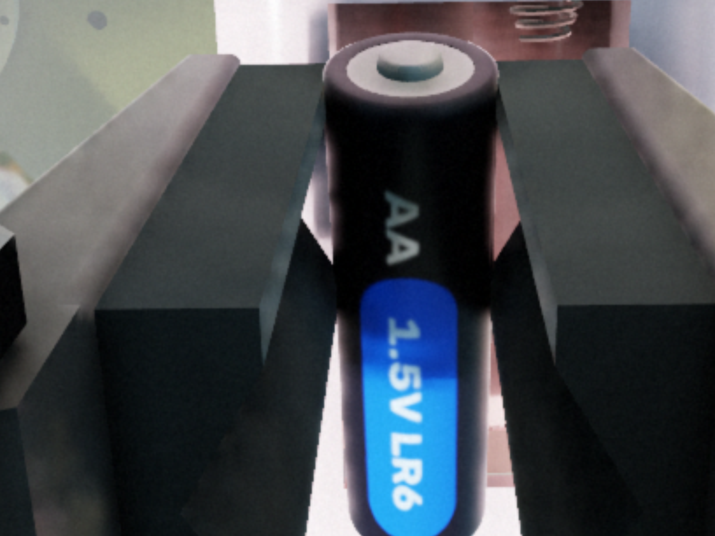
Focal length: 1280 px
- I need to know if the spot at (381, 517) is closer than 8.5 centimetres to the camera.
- Nope
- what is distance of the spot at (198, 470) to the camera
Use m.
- 0.06 metres
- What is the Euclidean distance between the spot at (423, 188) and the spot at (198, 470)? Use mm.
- 44 millimetres
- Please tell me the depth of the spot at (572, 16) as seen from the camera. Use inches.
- 5 inches
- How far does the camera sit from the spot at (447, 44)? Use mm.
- 105 millimetres
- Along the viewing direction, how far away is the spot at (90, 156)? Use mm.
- 79 millimetres
